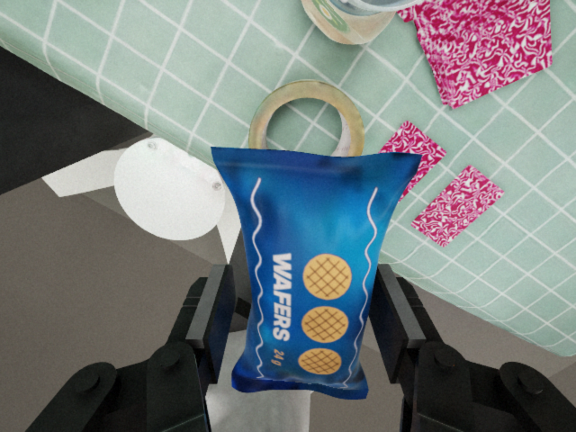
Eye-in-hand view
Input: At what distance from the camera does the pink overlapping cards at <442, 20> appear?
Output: about 24.2 cm
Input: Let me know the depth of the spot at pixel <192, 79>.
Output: about 26.9 cm
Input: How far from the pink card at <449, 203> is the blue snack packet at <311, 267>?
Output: about 28.6 cm
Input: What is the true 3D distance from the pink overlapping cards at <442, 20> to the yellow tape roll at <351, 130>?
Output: about 12.1 cm
